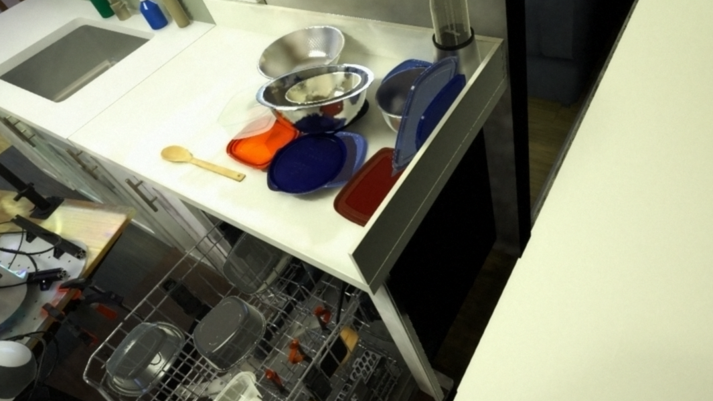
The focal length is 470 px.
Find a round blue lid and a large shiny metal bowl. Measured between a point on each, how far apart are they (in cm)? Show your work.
Round blue lid: pixel (300, 178), depth ~ 105.7 cm
Large shiny metal bowl: pixel (308, 114), depth ~ 104.1 cm
Difference across the image ~ 14.4 cm
Depth difference = 105.7 - 104.1 = 1.6 cm
Straight-line distance = sqrt(difference across the image**2 + depth difference**2) = sqrt(14.4**2 + 1.6**2) = 14.5 cm
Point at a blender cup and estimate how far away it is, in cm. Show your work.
Location: (456, 27)
Edges: (431, 14), (467, 11)
Apparent span = sqrt((467 - 431)**2 + (14 - 11)**2) = 36 px
Real span ~ 7.9 cm
Depth = focal length * real span / apparent span = 470 * 7.9 / 36 = 103.1 cm
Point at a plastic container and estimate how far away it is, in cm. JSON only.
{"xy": [248, 324], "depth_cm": 117.5}
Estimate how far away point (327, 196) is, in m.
1.043
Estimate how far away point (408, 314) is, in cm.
126.8
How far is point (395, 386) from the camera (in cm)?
142.0
